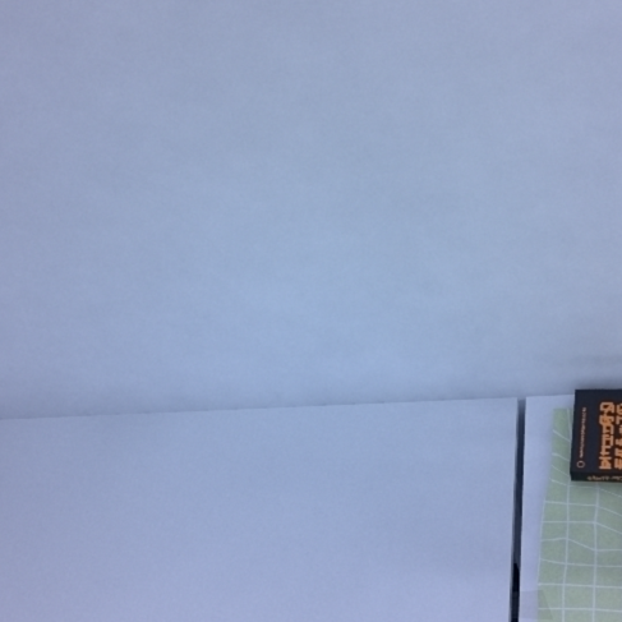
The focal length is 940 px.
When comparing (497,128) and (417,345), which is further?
(417,345)

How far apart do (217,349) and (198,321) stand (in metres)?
0.084

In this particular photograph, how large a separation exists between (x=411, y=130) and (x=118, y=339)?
785 mm

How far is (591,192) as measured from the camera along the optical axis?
137.7 cm

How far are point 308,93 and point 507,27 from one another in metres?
0.290

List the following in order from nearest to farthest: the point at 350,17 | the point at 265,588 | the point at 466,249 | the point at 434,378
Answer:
1. the point at 350,17
2. the point at 466,249
3. the point at 265,588
4. the point at 434,378

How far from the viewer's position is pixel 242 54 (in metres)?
1.303

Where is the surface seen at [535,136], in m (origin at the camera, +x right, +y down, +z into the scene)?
(0.314, -0.244, 1.320)

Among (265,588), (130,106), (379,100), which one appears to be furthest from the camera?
(265,588)

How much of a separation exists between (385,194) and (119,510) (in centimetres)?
86.9

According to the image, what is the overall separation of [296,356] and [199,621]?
51.1cm

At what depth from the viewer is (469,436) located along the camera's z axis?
174.1cm

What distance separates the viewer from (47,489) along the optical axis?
1965 mm

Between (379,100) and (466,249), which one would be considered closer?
(379,100)

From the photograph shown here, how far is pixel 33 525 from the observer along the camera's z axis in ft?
6.270

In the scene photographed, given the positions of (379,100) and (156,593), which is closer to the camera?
(379,100)

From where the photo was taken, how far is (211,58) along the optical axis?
131.6 cm

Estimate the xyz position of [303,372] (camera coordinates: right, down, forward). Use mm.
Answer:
(-15, 119, 1827)

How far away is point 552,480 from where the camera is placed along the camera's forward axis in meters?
1.625

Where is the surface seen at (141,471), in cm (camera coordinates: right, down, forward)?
(-34.7, 32.9, 192.2)

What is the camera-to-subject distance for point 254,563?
1.694 meters

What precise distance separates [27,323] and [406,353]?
747 mm

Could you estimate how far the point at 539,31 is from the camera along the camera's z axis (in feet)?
3.937
